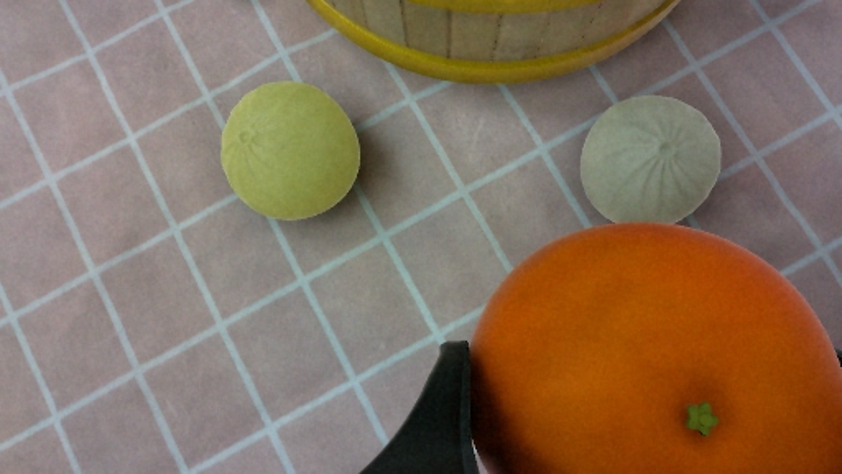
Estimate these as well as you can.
the yellow bun located at 291,163 grip opening: 2 inches
distance between the white bun located at 658,165 and the yellow bun located at 291,163: 5 inches
lens-to-yellow bun located at 291,163 distance: 7 inches
